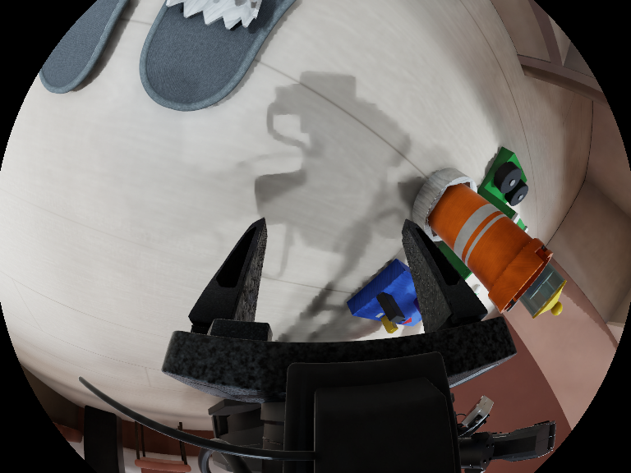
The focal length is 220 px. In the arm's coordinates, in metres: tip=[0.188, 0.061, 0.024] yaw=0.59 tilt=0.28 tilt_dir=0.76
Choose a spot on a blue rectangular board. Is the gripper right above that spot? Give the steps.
Blue rectangular board: pixel (389, 287)
Where the gripper would land: (304, 172)
Gap right in the picture ~ 0.111 m
Gap up in the picture ~ -0.167 m
Picture right, in the arm's axes = (cos(yaw), sin(yaw)) = (cos(0.59), sin(0.59)) = (0.831, 0.556)
Picture up, in the arm's axes = (-sin(yaw), cos(yaw)) = (-0.556, 0.831)
Move = gap right * picture right + gap up * picture up = 0.111 * (0.831, 0.556) + (-0.167) * (-0.556, 0.831) = (0.185, -0.077) m
Target = tip + move = (0.188, 0.061) + (0.185, -0.077) = (0.373, -0.016) m
Length of the move = sqrt(0.185**2 + (-0.077)**2) = 0.200 m
Lined up (within 0.02 m)? 0.200 >= 0.02, so no
